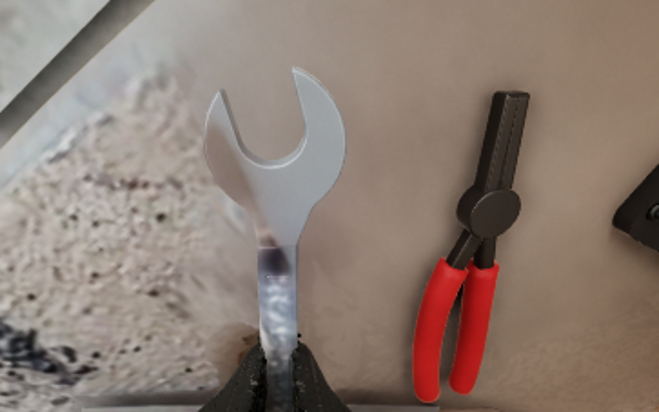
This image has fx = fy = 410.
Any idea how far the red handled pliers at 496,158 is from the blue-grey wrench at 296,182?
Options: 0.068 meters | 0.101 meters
0.101 meters
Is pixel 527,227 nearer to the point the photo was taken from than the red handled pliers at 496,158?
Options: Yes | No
No
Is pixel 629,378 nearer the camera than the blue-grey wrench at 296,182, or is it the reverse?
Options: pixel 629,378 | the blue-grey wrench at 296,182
the blue-grey wrench at 296,182
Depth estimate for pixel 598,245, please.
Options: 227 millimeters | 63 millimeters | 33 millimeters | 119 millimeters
227 millimeters
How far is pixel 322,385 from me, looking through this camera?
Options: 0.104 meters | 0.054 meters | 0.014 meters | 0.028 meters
0.104 meters
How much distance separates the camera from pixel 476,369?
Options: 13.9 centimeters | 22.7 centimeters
22.7 centimeters
